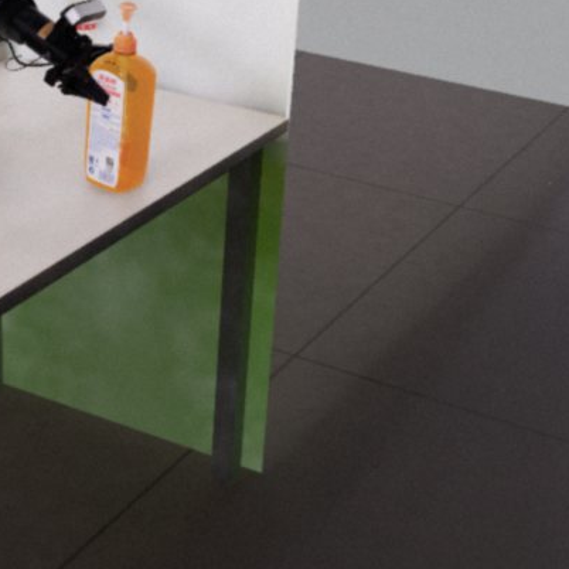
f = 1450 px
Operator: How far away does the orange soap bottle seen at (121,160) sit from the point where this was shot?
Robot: around 2.22 meters
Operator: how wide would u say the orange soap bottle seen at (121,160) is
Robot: around 0.10 meters
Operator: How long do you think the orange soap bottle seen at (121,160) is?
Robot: around 0.22 meters
